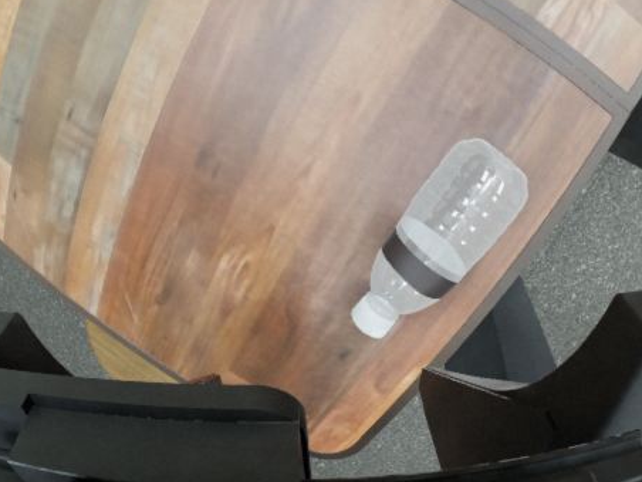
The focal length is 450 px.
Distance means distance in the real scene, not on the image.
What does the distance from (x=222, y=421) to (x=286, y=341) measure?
14.84 inches

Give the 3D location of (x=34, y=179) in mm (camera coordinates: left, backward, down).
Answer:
(304, -407, -64)

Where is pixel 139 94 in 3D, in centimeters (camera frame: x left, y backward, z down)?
(15.5, -34.8, -12.4)

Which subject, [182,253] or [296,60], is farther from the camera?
[182,253]

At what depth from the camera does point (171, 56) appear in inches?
13.01

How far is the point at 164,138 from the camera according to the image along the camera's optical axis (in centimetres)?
35.9

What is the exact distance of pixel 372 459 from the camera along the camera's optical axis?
1.395m

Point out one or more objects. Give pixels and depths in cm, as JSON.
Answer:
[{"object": "clear bottle", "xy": [416, 258], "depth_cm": 29.4}]

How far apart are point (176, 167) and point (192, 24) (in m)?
0.120

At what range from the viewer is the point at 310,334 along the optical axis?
0.399 metres

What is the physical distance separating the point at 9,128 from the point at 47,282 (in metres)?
0.180

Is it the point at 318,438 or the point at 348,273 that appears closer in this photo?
the point at 348,273

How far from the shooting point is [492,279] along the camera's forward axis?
34.4 centimetres

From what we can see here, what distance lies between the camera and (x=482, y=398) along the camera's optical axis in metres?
0.099

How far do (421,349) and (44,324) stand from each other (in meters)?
1.653

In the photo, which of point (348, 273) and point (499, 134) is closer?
point (499, 134)

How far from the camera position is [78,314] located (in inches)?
56.78

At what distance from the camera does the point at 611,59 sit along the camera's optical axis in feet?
0.857
